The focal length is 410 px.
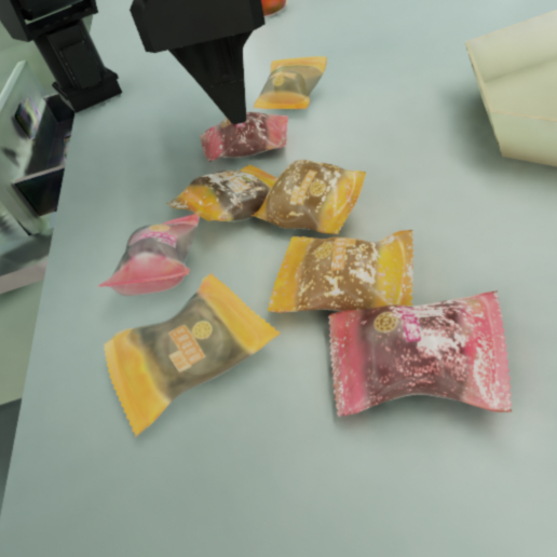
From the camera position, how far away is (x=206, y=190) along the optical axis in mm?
271

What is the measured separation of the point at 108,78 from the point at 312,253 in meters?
0.40

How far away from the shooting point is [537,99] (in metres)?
0.31

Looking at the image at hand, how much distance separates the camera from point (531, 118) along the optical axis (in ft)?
0.78

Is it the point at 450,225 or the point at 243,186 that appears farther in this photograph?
the point at 243,186

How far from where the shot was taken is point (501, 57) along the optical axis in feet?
1.11

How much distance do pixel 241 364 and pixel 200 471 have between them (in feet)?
0.17

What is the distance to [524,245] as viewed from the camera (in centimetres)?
22.2

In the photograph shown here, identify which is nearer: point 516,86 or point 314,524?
point 314,524

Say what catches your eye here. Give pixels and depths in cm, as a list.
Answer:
- orange candy packet (178, 347): 18.9 cm
- pink candy packet (221, 138): 32.9 cm

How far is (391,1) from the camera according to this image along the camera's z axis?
55.0cm

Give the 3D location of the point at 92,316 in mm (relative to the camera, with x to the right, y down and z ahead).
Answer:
(-111, 23, 248)

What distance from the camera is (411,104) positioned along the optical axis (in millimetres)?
352

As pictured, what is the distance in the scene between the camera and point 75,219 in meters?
0.33

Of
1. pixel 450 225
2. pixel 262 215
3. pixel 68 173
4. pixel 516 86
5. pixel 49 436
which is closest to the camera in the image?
pixel 49 436

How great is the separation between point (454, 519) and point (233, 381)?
0.349 feet

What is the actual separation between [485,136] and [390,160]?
0.07m

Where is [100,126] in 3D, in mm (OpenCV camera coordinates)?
(-187, -159, 444)
